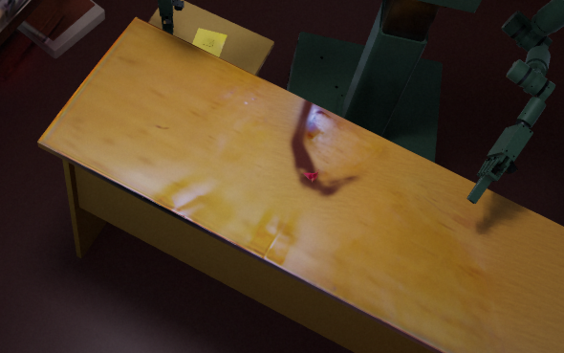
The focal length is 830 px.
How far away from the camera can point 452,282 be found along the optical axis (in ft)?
7.112

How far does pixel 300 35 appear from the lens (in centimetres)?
306.4

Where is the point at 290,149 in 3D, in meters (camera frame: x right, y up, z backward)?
(0.022, 0.074, -2.290)

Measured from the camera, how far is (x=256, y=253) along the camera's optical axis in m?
2.121

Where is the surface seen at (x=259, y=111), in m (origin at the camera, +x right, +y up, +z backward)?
(-0.063, 0.182, -2.336)

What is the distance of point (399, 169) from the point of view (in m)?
2.312

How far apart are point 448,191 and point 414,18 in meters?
0.493

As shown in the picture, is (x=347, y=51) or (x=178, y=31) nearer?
(x=178, y=31)

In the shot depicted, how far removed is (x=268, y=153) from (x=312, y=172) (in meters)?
0.131

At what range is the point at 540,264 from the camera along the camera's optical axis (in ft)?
7.331

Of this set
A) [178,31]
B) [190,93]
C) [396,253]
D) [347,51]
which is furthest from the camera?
[347,51]

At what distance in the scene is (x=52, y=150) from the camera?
7.157ft

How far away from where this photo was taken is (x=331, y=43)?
3068 mm

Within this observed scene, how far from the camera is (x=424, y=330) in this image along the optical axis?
2.091 metres

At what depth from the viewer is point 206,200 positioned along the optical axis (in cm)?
217.4

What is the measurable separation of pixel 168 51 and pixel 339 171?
60.6 centimetres

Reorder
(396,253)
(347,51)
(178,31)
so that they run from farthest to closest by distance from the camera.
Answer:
(347,51) > (178,31) > (396,253)

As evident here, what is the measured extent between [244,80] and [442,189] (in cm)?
63.4

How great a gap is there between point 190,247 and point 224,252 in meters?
0.130

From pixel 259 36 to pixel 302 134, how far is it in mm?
625

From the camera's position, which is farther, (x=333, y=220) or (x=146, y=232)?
(x=146, y=232)

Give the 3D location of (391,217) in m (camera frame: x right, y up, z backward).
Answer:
(0.292, -0.110, -2.234)
